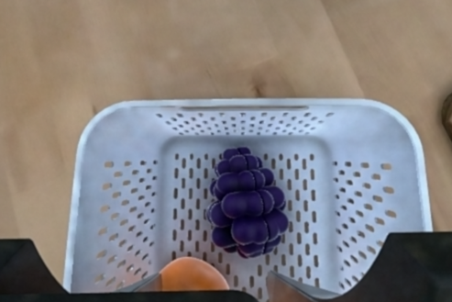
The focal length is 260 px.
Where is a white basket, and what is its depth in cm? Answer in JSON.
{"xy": [130, 130], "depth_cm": 15.0}
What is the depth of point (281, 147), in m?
0.195
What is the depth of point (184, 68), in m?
0.211
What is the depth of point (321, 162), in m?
0.191
